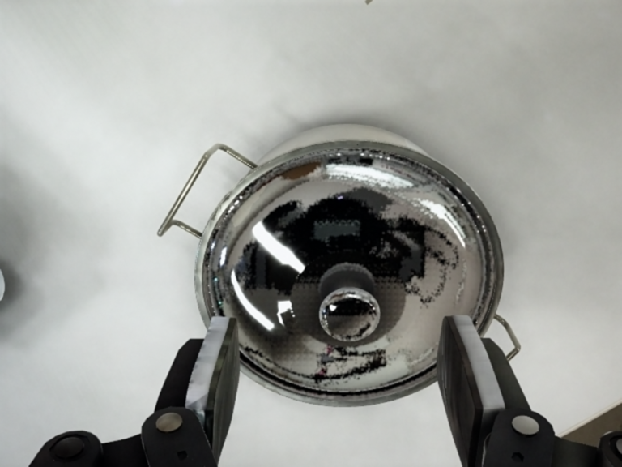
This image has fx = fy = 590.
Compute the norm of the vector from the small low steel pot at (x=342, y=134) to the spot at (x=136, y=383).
0.147 meters
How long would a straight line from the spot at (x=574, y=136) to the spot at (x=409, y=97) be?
0.060 meters
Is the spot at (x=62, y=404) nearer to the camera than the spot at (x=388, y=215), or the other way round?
The spot at (x=388, y=215)
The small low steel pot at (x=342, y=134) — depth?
0.193 meters
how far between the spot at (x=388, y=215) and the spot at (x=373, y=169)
0.014 meters
